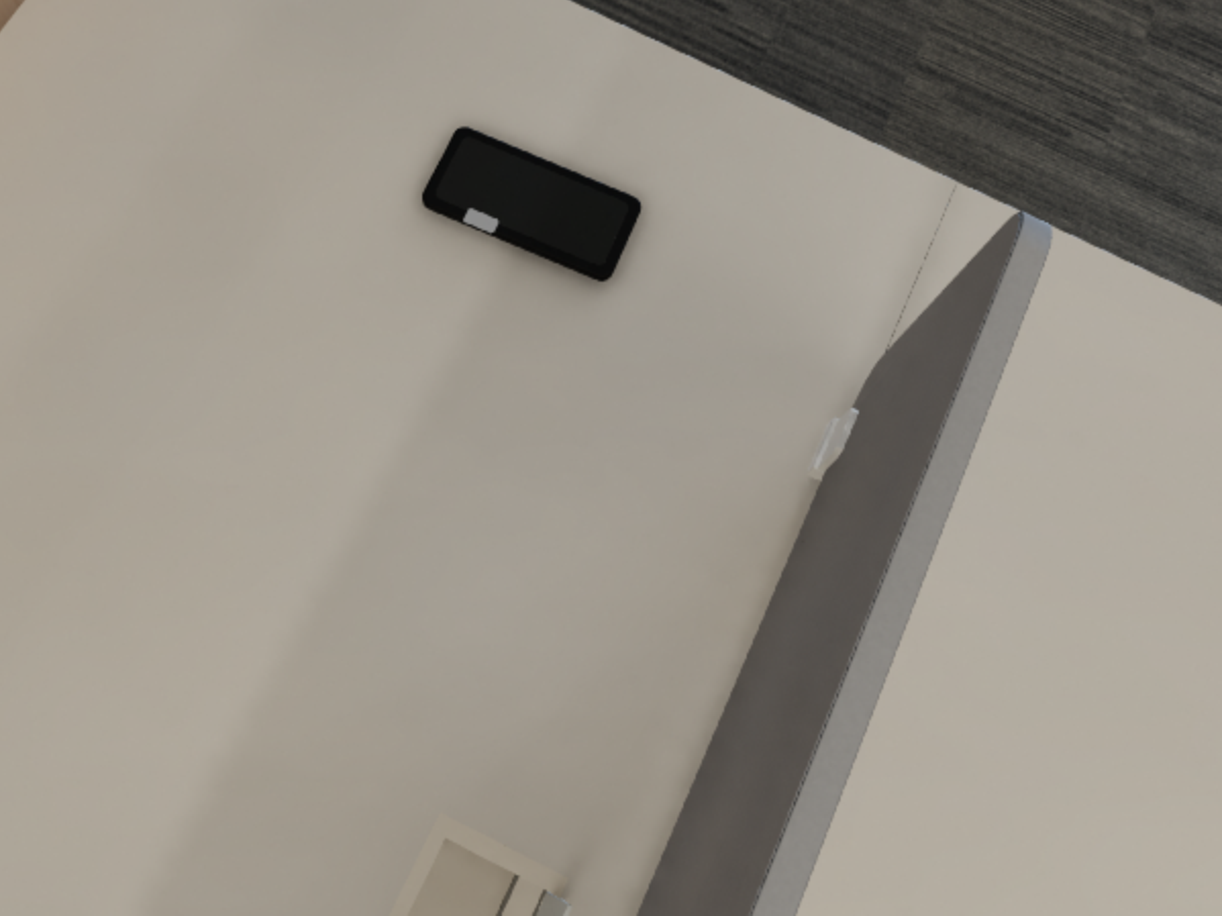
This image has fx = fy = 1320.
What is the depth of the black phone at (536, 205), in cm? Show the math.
Physical size ~ 15.1 cm
Opposite edges: (438, 164), (626, 243)
Size in pixels = sqrt((626 - 438)**2 + (243 - 164)**2) = 204 px
Distance from the camera = focal length * physical size / size in pixels = 1320 * 15.1 / 204 = 97.7 cm
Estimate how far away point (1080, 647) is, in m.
0.908
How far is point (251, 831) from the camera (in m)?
0.817
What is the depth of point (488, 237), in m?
0.971
